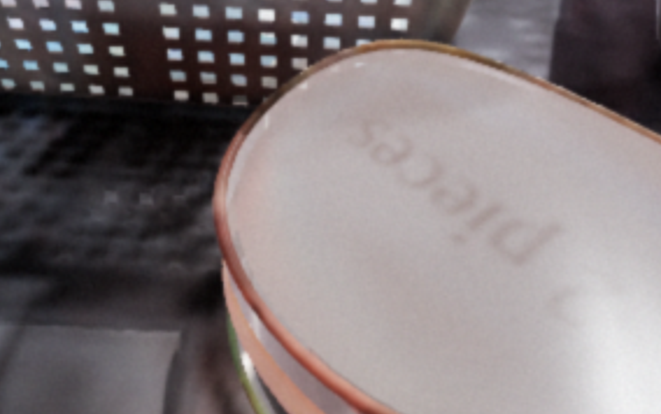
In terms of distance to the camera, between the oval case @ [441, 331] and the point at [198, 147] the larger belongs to the point at [198, 147].
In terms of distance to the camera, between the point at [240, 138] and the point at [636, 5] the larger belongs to the point at [636, 5].
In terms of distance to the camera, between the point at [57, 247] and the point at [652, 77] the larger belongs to the point at [652, 77].
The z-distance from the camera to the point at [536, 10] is 44.1 cm.
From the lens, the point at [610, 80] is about 39.4 cm away.
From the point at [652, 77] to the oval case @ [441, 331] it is 24.9 cm.
